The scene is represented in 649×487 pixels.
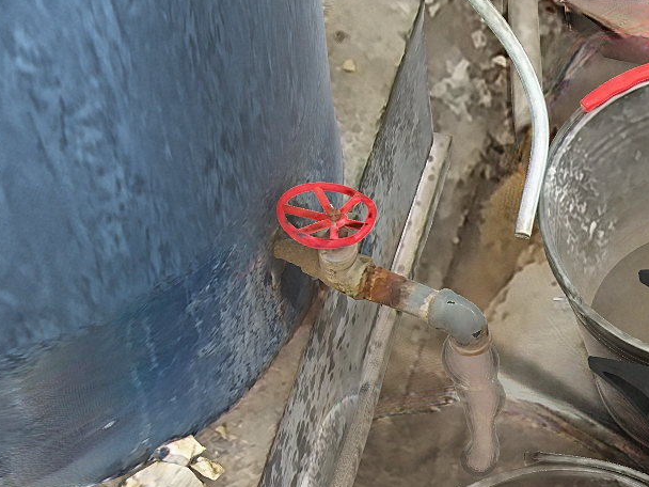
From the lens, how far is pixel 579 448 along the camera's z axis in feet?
8.654

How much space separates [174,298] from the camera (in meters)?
2.009

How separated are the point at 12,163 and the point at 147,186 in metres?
0.136

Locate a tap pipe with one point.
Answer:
(343,278)

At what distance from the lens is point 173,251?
195.9 centimetres

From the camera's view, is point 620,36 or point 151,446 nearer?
point 151,446

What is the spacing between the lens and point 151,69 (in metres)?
1.778

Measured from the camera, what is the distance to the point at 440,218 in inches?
109.93

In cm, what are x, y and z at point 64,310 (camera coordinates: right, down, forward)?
(-19.2, 4.9, 193.6)

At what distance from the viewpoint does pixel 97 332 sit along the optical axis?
6.498ft

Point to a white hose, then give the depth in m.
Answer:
[534, 101], 2.432 m

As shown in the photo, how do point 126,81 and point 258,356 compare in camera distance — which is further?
point 258,356

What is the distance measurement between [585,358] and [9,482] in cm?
77.5

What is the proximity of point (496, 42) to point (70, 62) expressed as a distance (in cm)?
126.4

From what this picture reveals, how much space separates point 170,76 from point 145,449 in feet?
1.482

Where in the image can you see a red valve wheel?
(364,231)

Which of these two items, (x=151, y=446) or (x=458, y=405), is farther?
(x=458, y=405)

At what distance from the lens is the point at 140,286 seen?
1964mm

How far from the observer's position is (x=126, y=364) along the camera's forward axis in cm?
203.5

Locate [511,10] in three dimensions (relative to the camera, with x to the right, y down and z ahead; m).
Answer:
(0.208, -0.259, 2.902)
